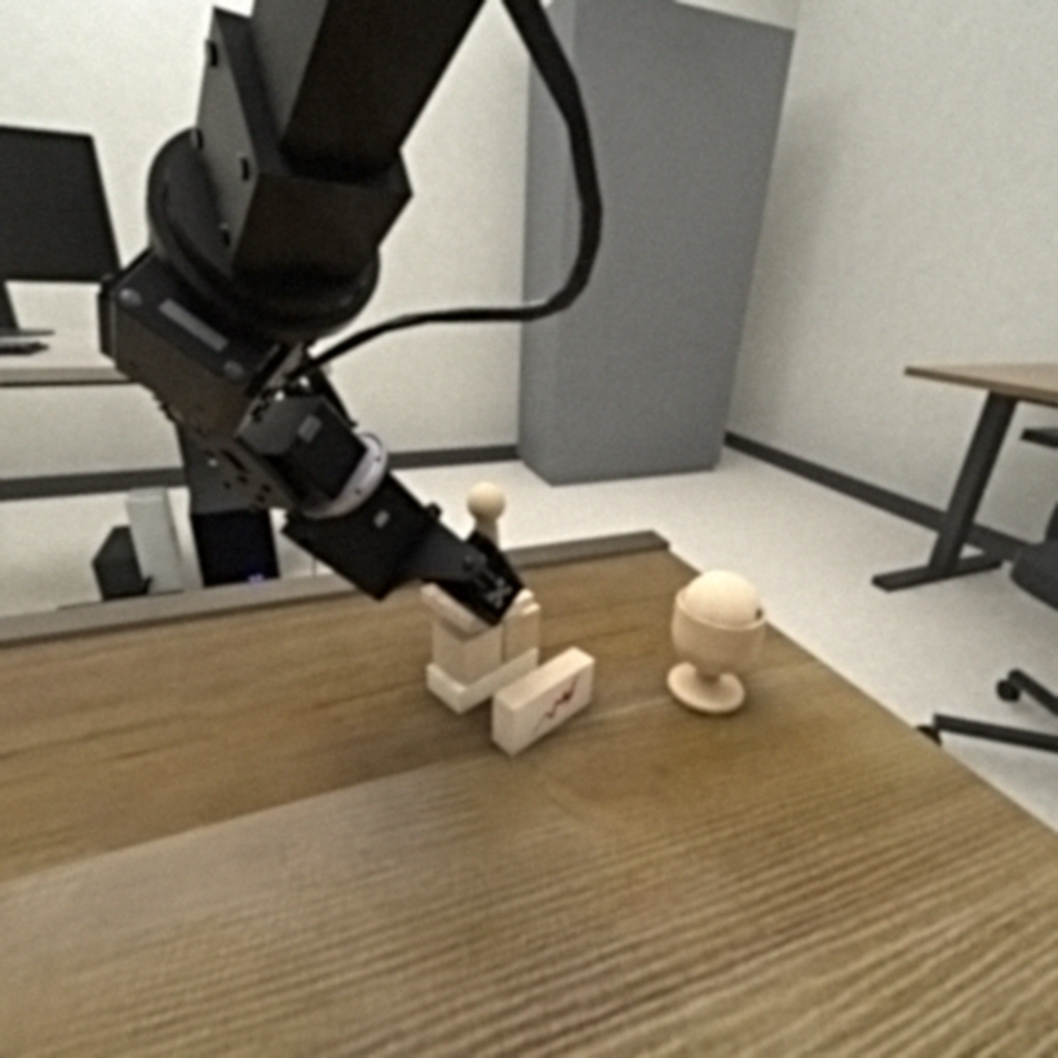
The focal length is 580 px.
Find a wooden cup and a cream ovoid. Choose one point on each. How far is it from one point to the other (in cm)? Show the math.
Wooden cup: at (714, 660), depth ≈ 30.4 cm
Cream ovoid: at (711, 597), depth ≈ 30.2 cm
Difference across the image ≈ 3.4 cm
Depth difference = 30.4 − 30.2 = 0.2 cm
Total distance = √(difference across the image² + depth difference²) = √(3.4² + 0.2²) = 3.4 cm
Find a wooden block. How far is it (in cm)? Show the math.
Position in the image: (515, 728)
Edge pixels: (493, 731), (593, 662)
Span in pixels = √((593 − 493)² + (731 − 662)²) = 121 px
True span ≈ 6.5 cm
Distance = focal length × true span / span in pixels = 580 × 6.5 / 121 = 31.2 cm
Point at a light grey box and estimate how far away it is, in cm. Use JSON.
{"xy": [156, 561], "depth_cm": 149.1}
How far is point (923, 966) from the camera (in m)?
0.207
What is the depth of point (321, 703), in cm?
32.0
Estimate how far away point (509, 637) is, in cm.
32.7
